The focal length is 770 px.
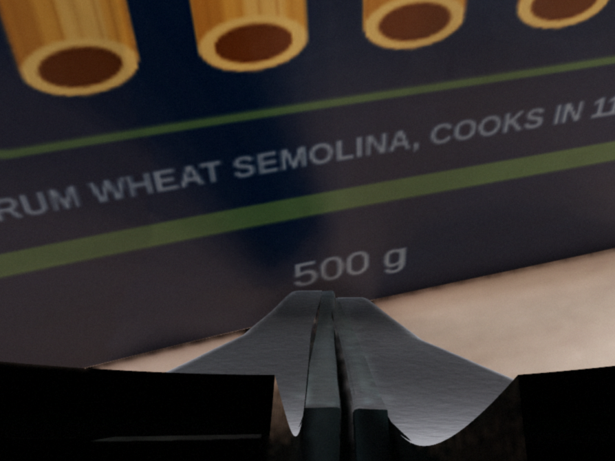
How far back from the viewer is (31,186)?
9.6 cm

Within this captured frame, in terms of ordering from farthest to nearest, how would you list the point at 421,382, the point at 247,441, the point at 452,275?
the point at 452,275
the point at 421,382
the point at 247,441

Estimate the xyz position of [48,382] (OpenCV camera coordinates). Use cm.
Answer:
(-0.6, 0.4, 1.8)

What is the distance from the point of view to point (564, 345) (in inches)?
4.87

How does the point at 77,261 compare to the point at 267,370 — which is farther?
the point at 77,261

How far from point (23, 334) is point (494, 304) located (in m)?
0.07

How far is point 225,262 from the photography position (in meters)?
0.11

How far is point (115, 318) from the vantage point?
11.5 cm

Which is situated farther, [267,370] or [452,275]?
[452,275]

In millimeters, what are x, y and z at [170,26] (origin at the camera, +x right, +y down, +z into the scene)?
(-15, -23, 87)

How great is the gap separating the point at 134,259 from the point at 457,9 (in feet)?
0.18

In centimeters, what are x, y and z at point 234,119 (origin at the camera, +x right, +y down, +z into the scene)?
(-0.9, -1.4, 9.8)

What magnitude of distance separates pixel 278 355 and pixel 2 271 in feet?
0.18

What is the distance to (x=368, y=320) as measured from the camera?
89 millimetres

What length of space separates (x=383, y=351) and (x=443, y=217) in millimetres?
55

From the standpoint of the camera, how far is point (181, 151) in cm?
9.9

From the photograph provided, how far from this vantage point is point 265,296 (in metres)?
0.12

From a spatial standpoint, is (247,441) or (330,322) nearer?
(247,441)

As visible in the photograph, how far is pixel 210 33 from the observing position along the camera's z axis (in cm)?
8.9

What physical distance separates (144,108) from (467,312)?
2.56 inches

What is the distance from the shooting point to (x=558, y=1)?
0.10 m

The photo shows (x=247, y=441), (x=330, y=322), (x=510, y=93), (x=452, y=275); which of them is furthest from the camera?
(x=452, y=275)

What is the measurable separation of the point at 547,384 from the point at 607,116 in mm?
108
